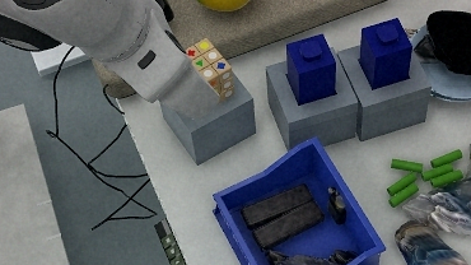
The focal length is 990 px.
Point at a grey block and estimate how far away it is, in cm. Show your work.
Location: (376, 114)
Endpoints: (355, 94), (427, 76)
Span in the image = √((427 − 355)² + (94 − 76)²) = 74 px
True span ≈ 9.4 cm
Depth = focal length × true span / span in the image = 990 × 9.4 / 74 = 125.8 cm
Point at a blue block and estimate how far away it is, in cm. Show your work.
Location: (304, 57)
Endpoints: (302, 39), (320, 99)
Span in the image = √((320 − 302)² + (99 − 39)²) = 63 px
True span ≈ 7.9 cm
Depth = focal length × true span / span in the image = 990 × 7.9 / 63 = 124.1 cm
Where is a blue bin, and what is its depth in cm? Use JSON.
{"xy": [288, 255], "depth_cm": 122.1}
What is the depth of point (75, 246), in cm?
206.4
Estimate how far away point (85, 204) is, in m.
2.11
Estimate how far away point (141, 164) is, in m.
2.15
